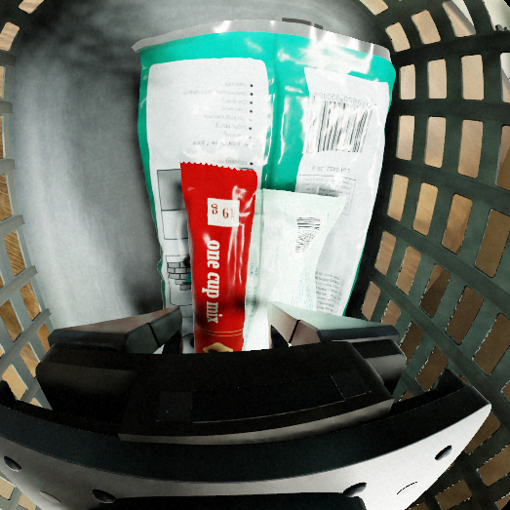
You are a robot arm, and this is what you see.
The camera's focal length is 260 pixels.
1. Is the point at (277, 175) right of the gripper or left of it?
Right
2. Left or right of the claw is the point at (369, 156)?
Right
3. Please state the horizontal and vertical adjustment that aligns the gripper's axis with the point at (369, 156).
Right: 7.8 centimetres; up: 8.4 centimetres
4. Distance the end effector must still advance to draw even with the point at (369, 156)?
1.1 centimetres
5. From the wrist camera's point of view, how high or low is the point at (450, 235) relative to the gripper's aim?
Up: 3.2 centimetres
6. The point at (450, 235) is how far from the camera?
20.0 centimetres
